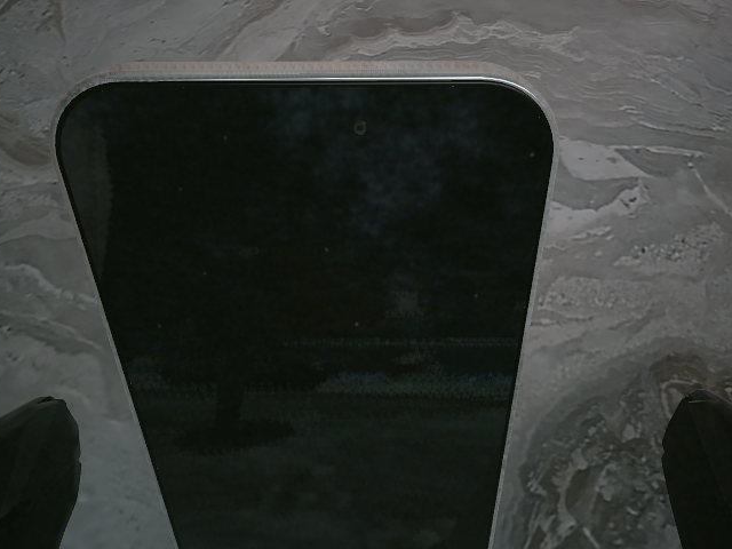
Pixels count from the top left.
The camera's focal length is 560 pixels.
Where along the depth axis is the black phone near <284, 337>, counting from the camera? (in cm)

9.5 cm.

Please tell me the depth of pixel <69, 50> as seen from the camera. (in cm)

25.9 cm.

depth check: pixel <694, 61> vs pixel <297, 292>, which is farther

Pixel <694, 61>.

Please report the distance between the lens and pixel <93, 150>. (in cm)

7.8 cm.

In terms of distance from the camera, by what margin does pixel <359, 376> exceed pixel <191, 167>? (in cm)

2.0 cm.

what is distance of pixel <598, 146> to the camera
(in cm)

23.3 cm.

